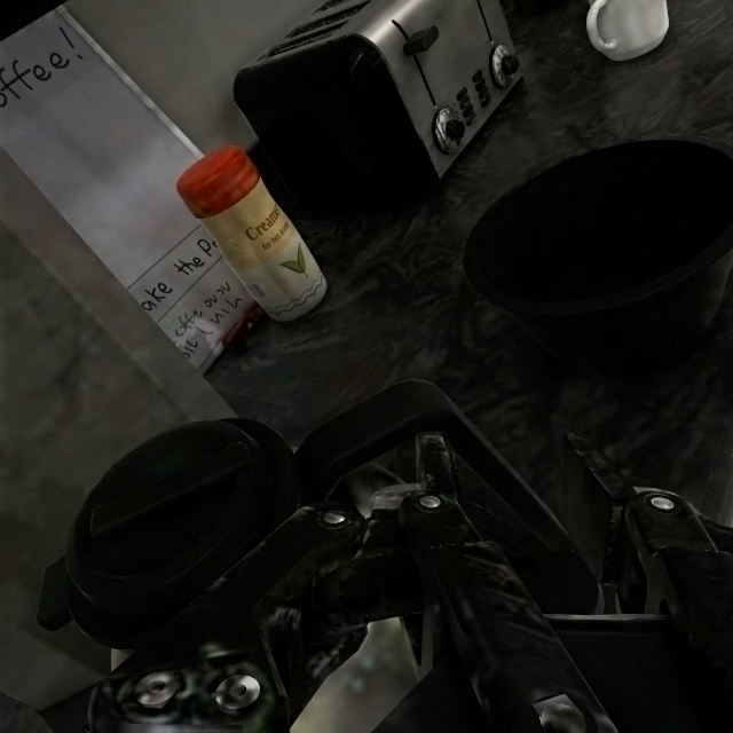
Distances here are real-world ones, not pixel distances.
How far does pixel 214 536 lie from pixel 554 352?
0.944ft

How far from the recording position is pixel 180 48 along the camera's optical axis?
2.419ft

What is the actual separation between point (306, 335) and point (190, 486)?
409 mm

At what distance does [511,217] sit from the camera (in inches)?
18.48

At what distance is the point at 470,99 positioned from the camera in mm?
722

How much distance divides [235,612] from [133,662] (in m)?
0.015

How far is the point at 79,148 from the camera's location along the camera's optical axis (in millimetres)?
619

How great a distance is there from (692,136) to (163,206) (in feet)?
1.627

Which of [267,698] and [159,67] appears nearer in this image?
[267,698]

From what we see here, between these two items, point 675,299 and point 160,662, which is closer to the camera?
point 160,662

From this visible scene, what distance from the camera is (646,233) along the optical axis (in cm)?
46.7

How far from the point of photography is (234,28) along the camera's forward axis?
788 mm

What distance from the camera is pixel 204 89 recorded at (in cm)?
76.6

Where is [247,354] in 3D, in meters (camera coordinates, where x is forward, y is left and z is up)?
(0.656, 0.124, 0.013)

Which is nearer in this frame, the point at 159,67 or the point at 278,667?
the point at 278,667

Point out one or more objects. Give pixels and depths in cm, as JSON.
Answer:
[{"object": "black tapered container", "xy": [585, 278], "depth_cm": 48.7}, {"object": "toaster", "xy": [378, 133], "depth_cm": 66.0}, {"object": "creamer jar", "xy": [285, 257], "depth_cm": 61.5}]

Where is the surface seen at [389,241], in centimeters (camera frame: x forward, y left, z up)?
(68.8, -2.6, 13.8)

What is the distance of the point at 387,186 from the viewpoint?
70.3 cm
